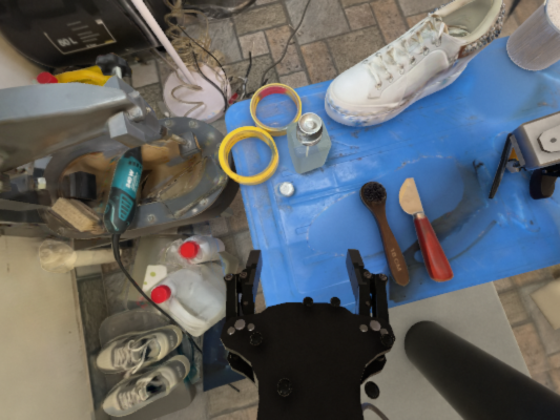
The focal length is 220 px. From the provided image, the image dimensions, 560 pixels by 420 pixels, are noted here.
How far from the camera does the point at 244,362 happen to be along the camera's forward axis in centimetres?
12.5

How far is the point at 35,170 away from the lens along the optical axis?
49.8cm

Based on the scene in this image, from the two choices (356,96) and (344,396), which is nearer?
(344,396)

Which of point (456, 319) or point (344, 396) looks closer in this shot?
point (344, 396)

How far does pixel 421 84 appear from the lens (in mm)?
341

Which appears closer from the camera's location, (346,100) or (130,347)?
(346,100)

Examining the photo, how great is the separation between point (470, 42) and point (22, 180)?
0.839 m

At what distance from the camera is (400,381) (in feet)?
1.844

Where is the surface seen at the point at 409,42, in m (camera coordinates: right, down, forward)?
(0.195, -0.250, 0.315)

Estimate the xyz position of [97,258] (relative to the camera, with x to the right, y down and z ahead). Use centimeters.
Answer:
(-64.7, 17.5, 84.9)

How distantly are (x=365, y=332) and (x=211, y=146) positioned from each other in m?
0.521

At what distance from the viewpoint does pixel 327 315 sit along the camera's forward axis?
0.122m

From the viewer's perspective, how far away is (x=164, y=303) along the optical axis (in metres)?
0.650

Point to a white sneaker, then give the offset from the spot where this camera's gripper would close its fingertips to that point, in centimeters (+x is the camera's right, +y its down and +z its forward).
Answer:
(369,103), offset (12.7, -21.1, 16.7)

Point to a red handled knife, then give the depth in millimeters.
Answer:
(436, 257), 321 millimeters

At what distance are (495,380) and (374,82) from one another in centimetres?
51.5

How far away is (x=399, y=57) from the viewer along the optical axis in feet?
1.055

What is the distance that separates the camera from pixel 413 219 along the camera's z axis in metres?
0.351

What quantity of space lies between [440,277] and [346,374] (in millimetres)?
309
